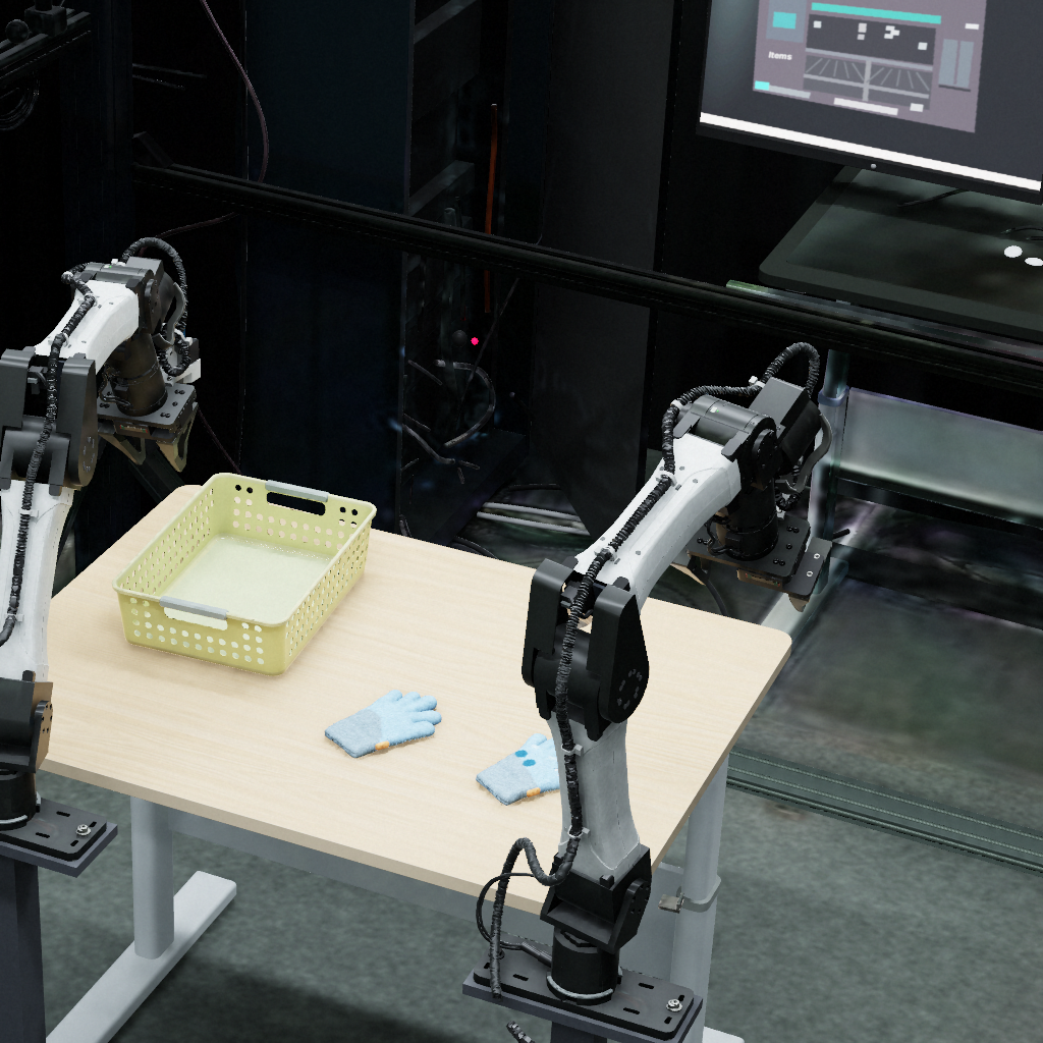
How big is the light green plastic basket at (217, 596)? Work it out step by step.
Actual span ≈ 23.9 cm
Edge pixels: (142, 548), (346, 595)
Span in the image = √((346 − 142)² + (595 − 548)²) = 209 px
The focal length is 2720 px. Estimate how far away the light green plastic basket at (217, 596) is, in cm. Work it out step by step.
Depth = focal length × actual span / span in the image = 2720 × 23.9 / 209 = 311.0 cm
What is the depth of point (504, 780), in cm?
282.9
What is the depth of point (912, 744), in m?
4.065
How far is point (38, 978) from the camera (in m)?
2.826
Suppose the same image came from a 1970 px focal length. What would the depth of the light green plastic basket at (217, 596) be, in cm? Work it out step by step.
Depth = focal length × actual span / span in the image = 1970 × 23.9 / 209 = 225.3 cm
